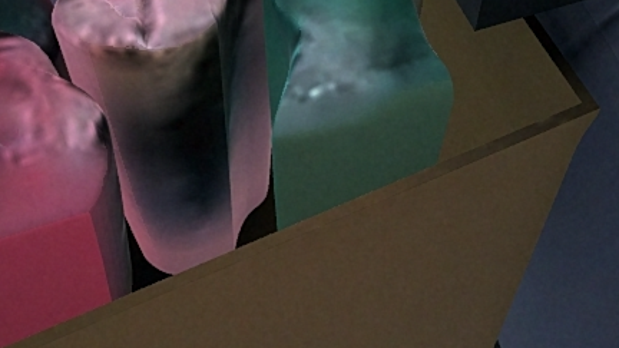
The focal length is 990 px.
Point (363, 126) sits 35 cm from the camera.
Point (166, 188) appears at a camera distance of 43 cm.
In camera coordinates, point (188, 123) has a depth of 39 cm.
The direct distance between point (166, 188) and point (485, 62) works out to 15 cm.
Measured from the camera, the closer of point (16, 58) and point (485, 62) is point (16, 58).
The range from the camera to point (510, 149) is 36 cm.
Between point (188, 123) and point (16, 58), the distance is 7 cm.
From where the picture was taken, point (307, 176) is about 36 cm away.
